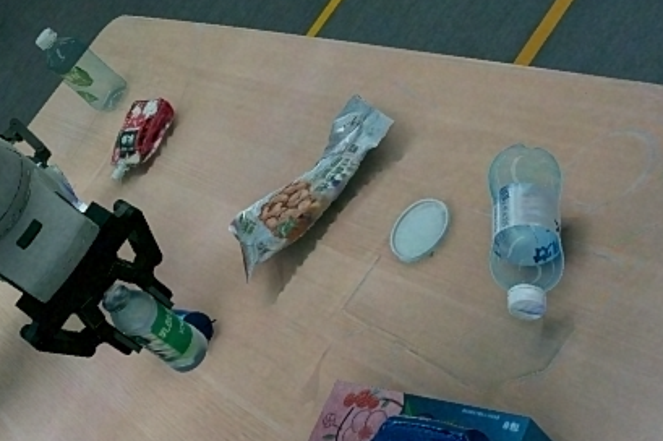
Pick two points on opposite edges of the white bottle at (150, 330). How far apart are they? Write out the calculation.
Physical size ≈ 3.7 cm
Edge pixels: (140, 345), (166, 309)
Size in the image = √((166 − 140)² + (345 − 309)²) = 44 px
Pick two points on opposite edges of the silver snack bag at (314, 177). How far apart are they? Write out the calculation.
Physical size ≈ 21.9 cm
Edge pixels: (242, 254), (379, 111)
Size in the image = √((379 − 242)² + (254 − 111)²) = 198 px
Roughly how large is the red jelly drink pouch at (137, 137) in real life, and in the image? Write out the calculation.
Physical size ≈ 12.1 cm
Edge pixels: (120, 170), (160, 97)
Size in the image = √((160 − 120)² + (170 − 97)²) = 83 px
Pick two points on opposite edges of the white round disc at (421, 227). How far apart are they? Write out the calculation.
Physical size ≈ 7.1 cm
Edge pixels: (395, 254), (445, 204)
Size in the image = √((445 − 395)² + (254 − 204)²) = 71 px
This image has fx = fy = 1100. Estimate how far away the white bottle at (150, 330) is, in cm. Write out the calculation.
Depth = focal length × physical size ÷ size in the image = 1100 × 3.7 ÷ 44 = 92.5 cm
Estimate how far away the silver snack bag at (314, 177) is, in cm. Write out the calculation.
Depth = focal length × physical size ÷ size in the image = 1100 × 21.9 ÷ 198 = 121.7 cm
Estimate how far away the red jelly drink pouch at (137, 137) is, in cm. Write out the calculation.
Depth = focal length × physical size ÷ size in the image = 1100 × 12.1 ÷ 83 = 160.4 cm
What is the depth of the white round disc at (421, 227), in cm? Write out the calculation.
Depth = focal length × physical size ÷ size in the image = 1100 × 7.1 ÷ 71 = 110.0 cm
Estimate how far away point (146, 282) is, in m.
0.886
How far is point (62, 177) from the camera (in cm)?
118.3
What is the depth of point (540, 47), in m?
2.283
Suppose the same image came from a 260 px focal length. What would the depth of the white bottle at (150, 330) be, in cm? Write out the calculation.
Depth = focal length × physical size ÷ size in the image = 260 × 3.7 ÷ 44 = 21.9 cm
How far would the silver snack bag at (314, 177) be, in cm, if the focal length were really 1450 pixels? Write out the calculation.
Depth = focal length × physical size ÷ size in the image = 1450 × 21.9 ÷ 198 = 160.4 cm
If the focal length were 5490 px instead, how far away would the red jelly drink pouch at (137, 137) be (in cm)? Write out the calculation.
Depth = focal length × physical size ÷ size in the image = 5490 × 12.1 ÷ 83 = 800.3 cm
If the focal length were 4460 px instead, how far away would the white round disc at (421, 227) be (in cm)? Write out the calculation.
Depth = focal length × physical size ÷ size in the image = 4460 × 7.1 ÷ 71 = 446.0 cm
